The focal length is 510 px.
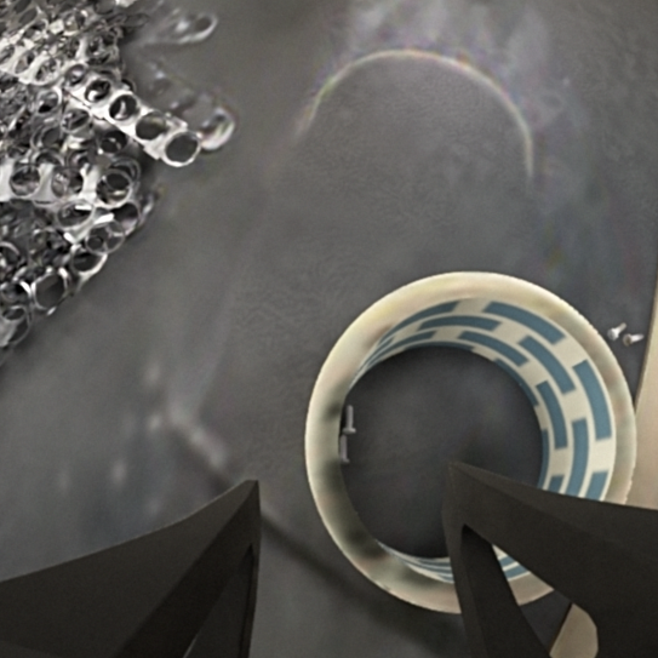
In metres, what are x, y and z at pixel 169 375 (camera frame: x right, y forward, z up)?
(-0.058, 0.181, -0.018)

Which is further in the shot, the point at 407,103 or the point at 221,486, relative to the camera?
the point at 407,103

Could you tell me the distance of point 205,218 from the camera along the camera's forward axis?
7.84 inches

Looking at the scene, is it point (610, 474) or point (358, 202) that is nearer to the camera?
point (610, 474)

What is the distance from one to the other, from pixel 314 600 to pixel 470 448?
75mm

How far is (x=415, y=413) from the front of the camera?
18.0cm

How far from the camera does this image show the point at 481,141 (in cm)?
21.5

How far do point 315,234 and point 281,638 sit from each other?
0.15 metres

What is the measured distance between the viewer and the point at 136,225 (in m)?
0.19

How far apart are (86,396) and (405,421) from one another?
0.382 ft

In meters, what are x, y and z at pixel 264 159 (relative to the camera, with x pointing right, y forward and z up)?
(-0.027, 0.208, 0.072)

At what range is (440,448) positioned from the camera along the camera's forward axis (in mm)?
176

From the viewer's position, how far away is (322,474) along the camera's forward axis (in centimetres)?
12.4

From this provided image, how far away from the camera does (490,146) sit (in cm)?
21.4

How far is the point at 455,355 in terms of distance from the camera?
186 mm

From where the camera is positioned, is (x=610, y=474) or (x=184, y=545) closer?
(x=184, y=545)

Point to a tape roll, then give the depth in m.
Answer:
(439, 308), 0.143 m

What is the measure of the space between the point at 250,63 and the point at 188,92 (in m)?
0.03
